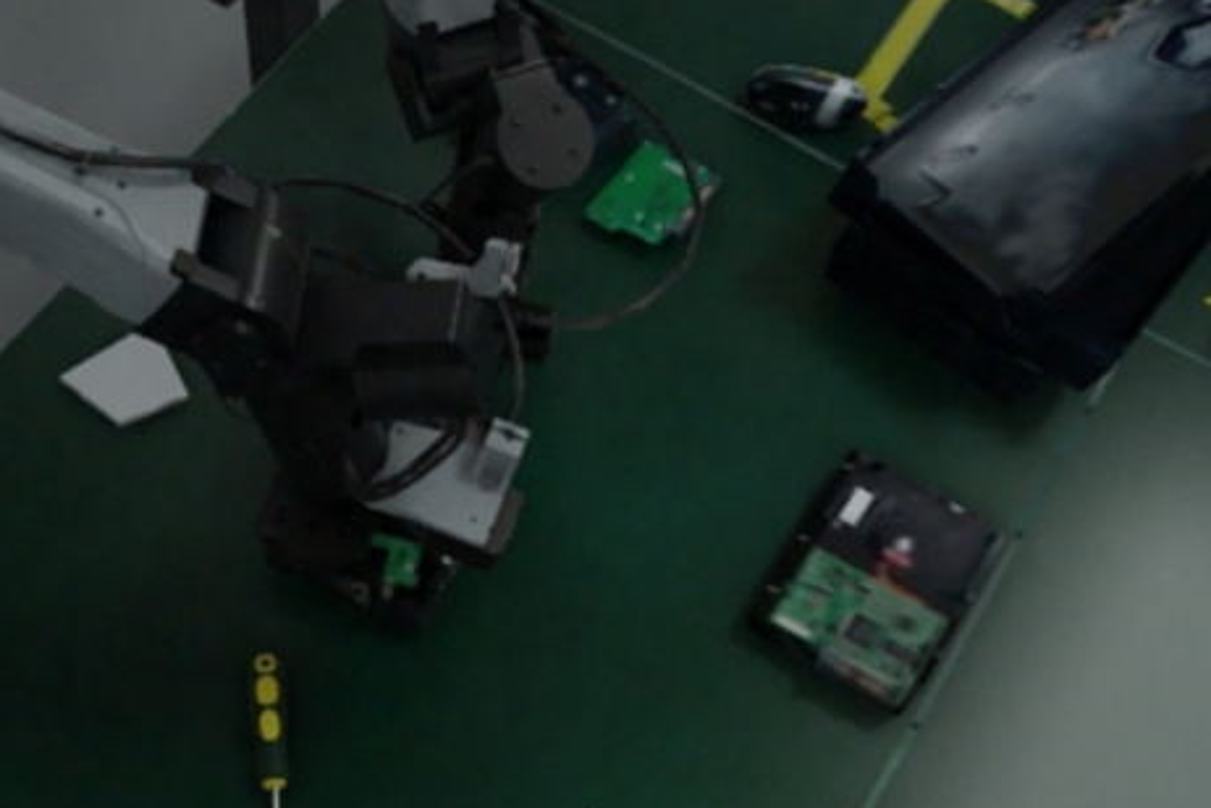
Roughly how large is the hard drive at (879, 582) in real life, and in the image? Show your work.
True size ~ 10.9 cm
Edges: (797, 534), (956, 627)
Apparent size = sqrt((956 - 797)**2 + (627 - 534)**2) = 184 px
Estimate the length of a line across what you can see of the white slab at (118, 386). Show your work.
True size ~ 5.6 cm
Edges: (89, 401), (170, 361)
Apparent size = sqrt((170 - 89)**2 + (401 - 361)**2) = 90 px
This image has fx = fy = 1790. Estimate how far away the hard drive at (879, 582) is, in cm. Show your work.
Distance = focal length * true size / apparent size = 1790 * 10.9 / 184 = 106.0 cm
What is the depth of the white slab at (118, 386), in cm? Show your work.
Distance = focal length * true size / apparent size = 1790 * 5.6 / 90 = 111.4 cm
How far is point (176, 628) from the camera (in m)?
1.047
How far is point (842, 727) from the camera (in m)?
1.049
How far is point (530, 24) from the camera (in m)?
1.110
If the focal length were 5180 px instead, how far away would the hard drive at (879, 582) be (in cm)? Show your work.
Distance = focal length * true size / apparent size = 5180 * 10.9 / 184 = 306.9 cm
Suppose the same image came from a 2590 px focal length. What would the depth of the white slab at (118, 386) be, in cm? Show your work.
Distance = focal length * true size / apparent size = 2590 * 5.6 / 90 = 161.2 cm
